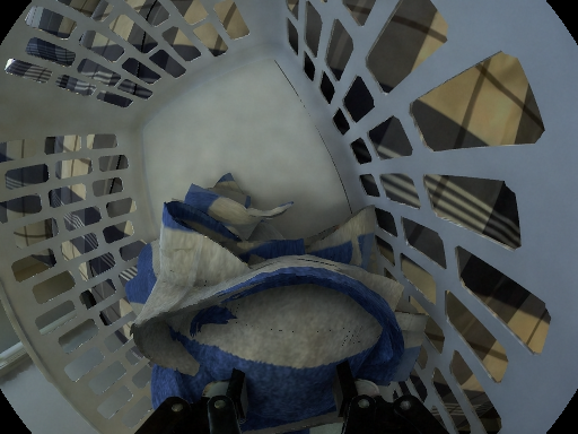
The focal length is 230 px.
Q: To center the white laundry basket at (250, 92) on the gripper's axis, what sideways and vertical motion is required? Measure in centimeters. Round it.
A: left: 5 / up: 20
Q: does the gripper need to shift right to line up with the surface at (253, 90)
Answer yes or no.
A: No.
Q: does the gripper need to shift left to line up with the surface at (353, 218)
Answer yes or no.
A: No.
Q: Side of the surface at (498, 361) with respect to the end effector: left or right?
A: right
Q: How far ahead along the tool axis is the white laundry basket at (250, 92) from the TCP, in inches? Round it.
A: 7
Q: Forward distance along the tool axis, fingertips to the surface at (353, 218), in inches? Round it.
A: 3
